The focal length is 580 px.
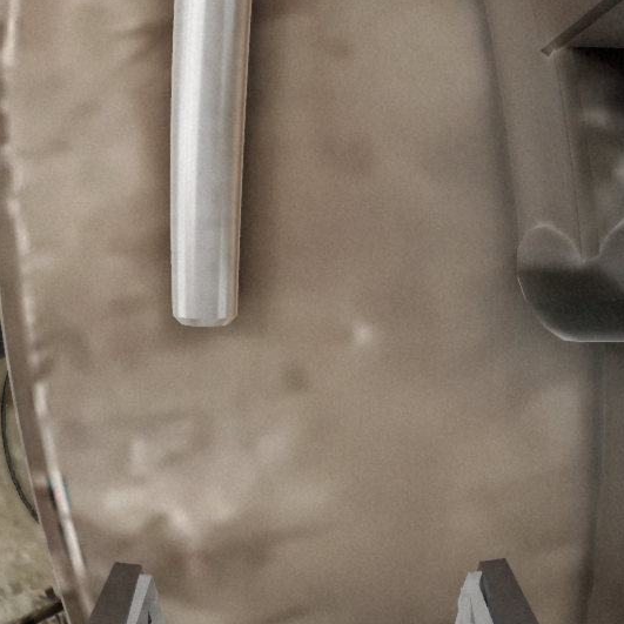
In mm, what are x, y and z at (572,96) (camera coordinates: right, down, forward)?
(38, -30, 74)

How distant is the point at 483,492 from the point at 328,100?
3.44 inches

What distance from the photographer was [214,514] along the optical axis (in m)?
0.112

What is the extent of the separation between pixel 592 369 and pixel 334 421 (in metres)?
0.057

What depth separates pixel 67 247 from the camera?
102 millimetres

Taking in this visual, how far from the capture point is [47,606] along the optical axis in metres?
0.793

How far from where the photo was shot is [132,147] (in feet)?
0.332

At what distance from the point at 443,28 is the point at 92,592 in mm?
140

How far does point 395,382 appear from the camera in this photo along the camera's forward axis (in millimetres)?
113

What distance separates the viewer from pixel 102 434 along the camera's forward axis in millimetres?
108

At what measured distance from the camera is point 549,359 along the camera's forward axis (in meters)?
0.116

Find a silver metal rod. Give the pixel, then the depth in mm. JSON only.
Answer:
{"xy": [207, 52], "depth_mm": 86}

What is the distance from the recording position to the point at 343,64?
0.339ft

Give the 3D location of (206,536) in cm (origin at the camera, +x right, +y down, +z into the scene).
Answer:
(-2.1, 4.7, 11.3)

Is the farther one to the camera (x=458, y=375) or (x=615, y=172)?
(x=458, y=375)

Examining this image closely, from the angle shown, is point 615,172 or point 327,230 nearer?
point 615,172

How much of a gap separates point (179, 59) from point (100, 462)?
7.8 centimetres
